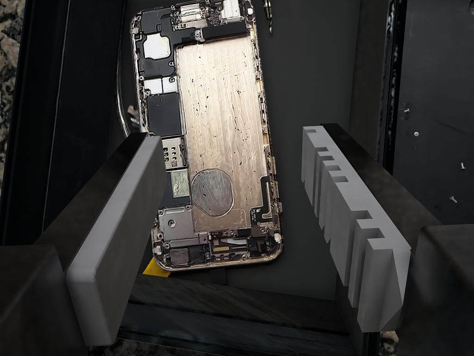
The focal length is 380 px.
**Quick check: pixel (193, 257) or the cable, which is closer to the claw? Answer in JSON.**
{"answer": "pixel (193, 257)"}

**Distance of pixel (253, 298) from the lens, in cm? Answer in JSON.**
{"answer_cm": 17.1}

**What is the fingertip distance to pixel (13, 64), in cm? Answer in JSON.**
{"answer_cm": 20.2}

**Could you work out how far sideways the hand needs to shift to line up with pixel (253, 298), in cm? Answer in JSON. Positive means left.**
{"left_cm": -0.9}

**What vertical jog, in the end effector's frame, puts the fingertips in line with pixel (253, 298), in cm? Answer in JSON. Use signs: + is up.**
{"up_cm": -9.2}

